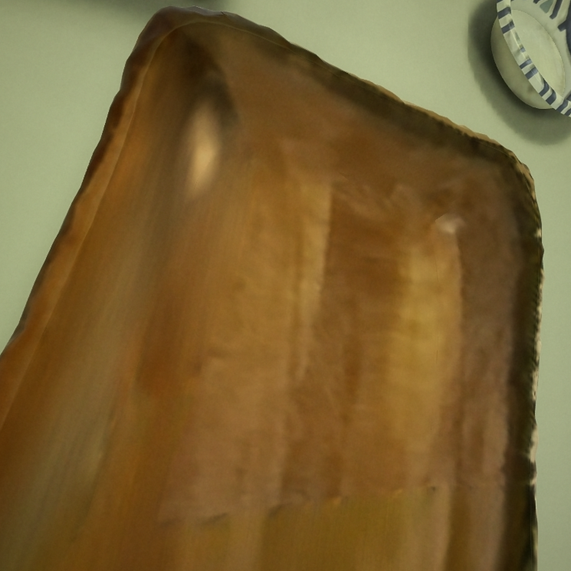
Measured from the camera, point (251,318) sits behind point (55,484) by 2.3 inches.
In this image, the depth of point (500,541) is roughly 7.4 inches.
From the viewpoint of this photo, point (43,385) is 4.7 inches away.
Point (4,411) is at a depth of 4.3 inches.
